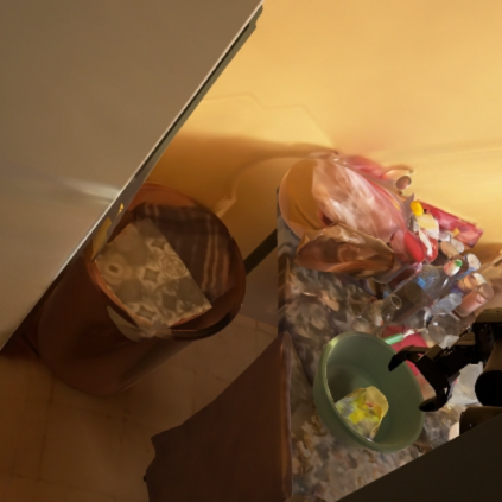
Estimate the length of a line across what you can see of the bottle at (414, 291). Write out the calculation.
Real size ≈ 7.6 cm
Edges: (407, 281), (425, 306)
Size in pixels = sqrt((425 - 407)^2 + (306 - 281)^2) = 31 px
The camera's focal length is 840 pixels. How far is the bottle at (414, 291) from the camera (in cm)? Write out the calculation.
Distance = focal length * real size / size in pixels = 840 * 7.6 / 31 = 205.9 cm
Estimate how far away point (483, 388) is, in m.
1.491
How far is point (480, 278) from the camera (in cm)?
240.7
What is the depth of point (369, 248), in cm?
220.1
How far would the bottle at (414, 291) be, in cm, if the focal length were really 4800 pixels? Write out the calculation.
Distance = focal length * real size / size in pixels = 4800 * 7.6 / 31 = 1176.8 cm
